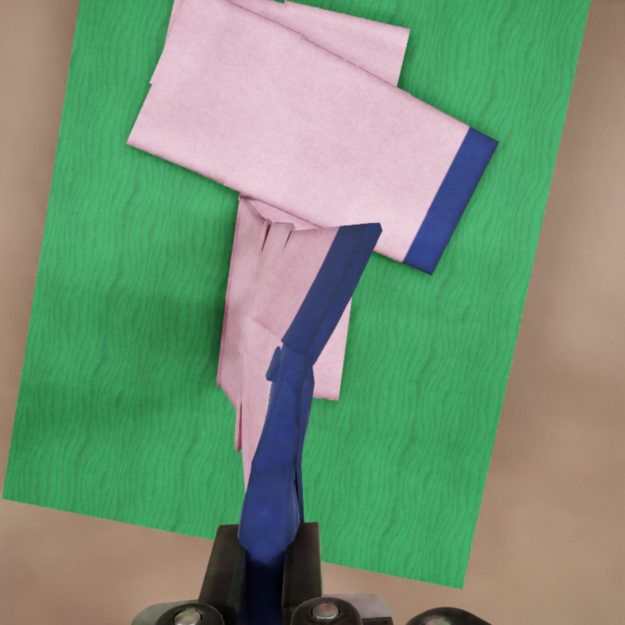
distance from the jogging trousers at 263,120 to point 257,37 is roughly 5.8cm
The z-distance from the camera to point 36,128 is 57.6cm.
Between point 347,328 and point 289,429, the distance is 34.6cm.
From the lens, the jogging trousers at 263,120 is about 48.0cm away.
Straight-line distance, point 325,565 to point 36,128: 45.2cm.
Of the two, point 347,328 and point 297,567, the farther is point 347,328.
